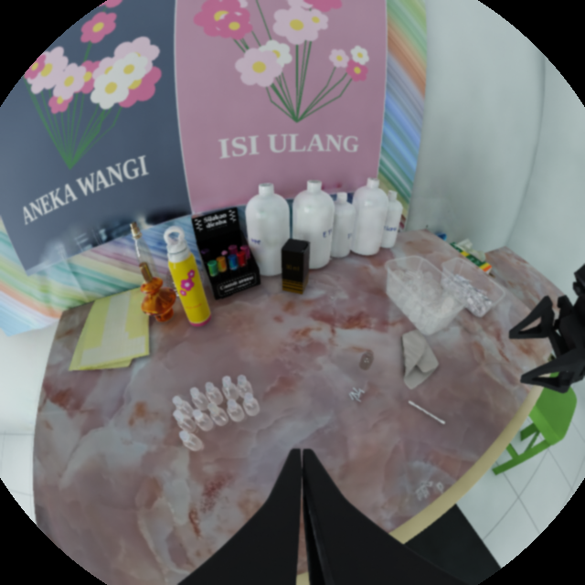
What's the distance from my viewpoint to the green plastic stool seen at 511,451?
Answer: approximately 54.9 cm
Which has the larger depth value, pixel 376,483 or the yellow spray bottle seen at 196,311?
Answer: the yellow spray bottle seen at 196,311
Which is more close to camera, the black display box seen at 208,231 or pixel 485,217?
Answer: the black display box seen at 208,231
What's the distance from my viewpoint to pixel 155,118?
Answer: approximately 32.2 cm
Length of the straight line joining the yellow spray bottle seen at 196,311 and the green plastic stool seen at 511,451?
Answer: approximately 130.7 cm
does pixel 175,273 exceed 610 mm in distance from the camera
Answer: no
